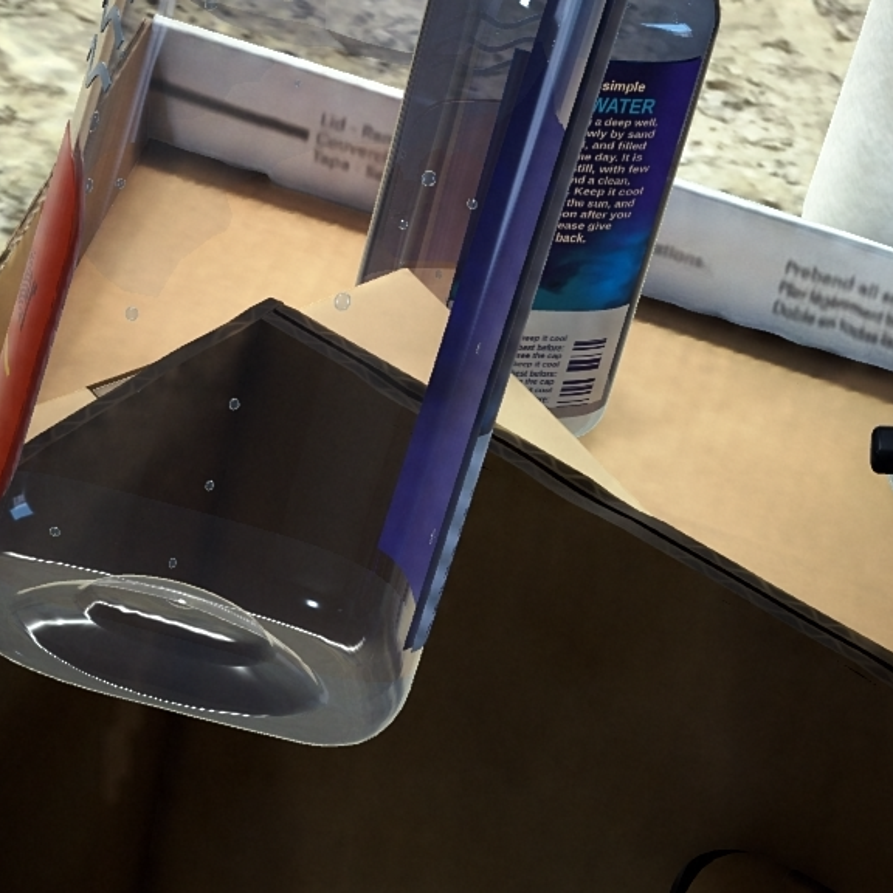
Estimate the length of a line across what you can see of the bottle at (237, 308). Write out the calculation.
Real size ~ 6.3 cm
Edges: (31, 248), (505, 388)
Size in the image = sqrt((505 - 31)**2 + (388 - 248)**2) = 494 px
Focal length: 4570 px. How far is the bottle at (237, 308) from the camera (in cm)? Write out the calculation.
Depth = focal length * real size / size in the image = 4570 * 6.3 / 494 = 58.3 cm
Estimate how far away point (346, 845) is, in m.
0.777
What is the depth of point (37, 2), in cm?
127.5
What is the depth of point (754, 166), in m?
1.292
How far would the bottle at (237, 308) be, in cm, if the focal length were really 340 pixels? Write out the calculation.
Depth = focal length * real size / size in the image = 340 * 6.3 / 494 = 4.3 cm
